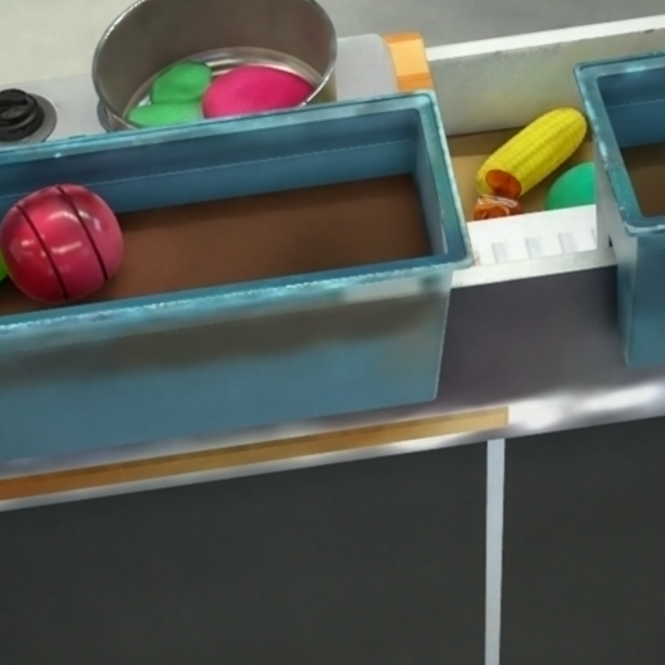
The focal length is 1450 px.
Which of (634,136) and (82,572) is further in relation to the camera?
(82,572)

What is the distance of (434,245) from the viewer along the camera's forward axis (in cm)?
61.8

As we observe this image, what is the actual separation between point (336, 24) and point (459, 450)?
109.8 cm

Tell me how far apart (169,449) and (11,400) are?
4.64 inches

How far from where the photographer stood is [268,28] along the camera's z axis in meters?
0.826

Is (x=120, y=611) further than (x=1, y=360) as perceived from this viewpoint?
Yes

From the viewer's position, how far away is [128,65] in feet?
2.662

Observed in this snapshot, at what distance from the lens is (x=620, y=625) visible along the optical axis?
972 millimetres

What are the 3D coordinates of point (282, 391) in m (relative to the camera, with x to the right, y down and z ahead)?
(-0.022, 0.026, 0.650)

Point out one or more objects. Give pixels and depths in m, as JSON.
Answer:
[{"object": "red toy", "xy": [55, 255], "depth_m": 0.593}, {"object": "stove knob", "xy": [6, 112], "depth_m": 0.848}, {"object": "teal bin", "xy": [298, 346], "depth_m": 0.617}]

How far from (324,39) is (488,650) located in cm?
43.1

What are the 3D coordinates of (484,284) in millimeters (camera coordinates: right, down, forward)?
(68, -21, 651)

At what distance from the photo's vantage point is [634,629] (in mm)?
979

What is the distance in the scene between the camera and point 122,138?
2.061 ft

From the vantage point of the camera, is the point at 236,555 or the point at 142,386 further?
the point at 236,555

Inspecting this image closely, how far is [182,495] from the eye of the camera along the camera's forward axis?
783 millimetres

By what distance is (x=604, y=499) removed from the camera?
2.749 ft

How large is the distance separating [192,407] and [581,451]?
24.6 centimetres
